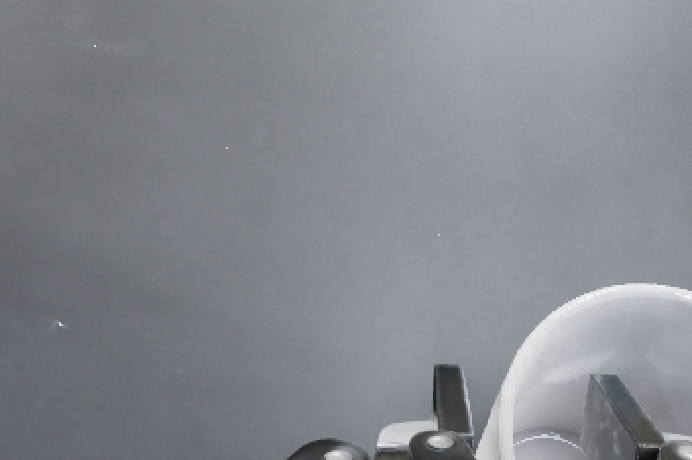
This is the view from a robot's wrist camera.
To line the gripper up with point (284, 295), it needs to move 9 cm to the left.
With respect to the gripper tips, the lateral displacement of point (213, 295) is 12 cm to the left.
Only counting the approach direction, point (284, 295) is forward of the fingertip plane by 14 cm.
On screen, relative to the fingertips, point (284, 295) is higher.
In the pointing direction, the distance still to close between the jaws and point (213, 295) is 14 cm.
